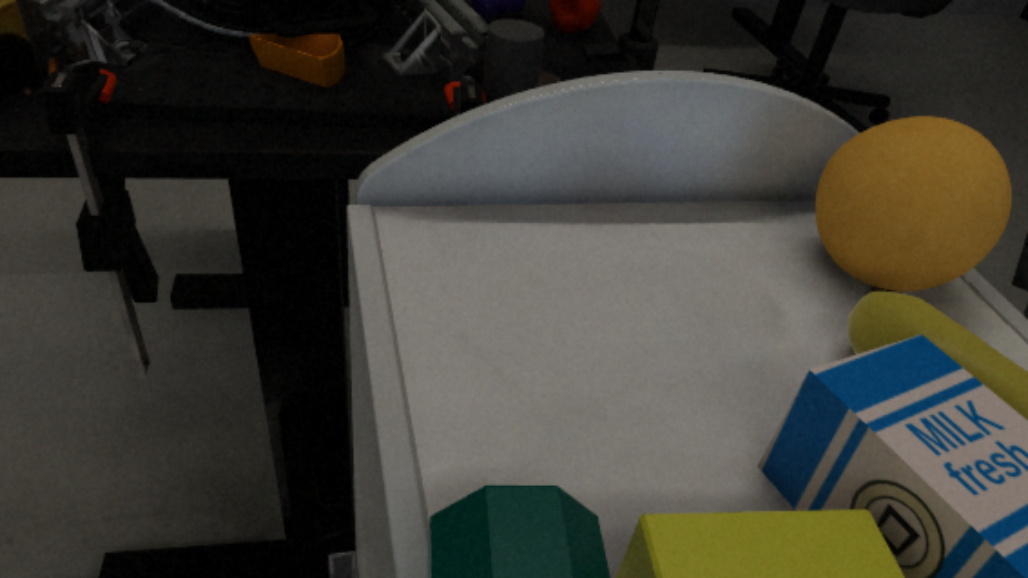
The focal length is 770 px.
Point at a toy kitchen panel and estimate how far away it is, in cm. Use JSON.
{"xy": [561, 127], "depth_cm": 30.1}
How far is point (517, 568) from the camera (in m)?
0.15
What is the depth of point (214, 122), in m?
0.57
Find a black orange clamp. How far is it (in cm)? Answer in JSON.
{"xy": [120, 256], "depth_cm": 55.3}
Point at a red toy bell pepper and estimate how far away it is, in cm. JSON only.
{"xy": [573, 0], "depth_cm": 74.4}
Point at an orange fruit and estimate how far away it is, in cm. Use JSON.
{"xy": [905, 183], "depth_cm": 26.9}
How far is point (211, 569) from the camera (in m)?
1.04
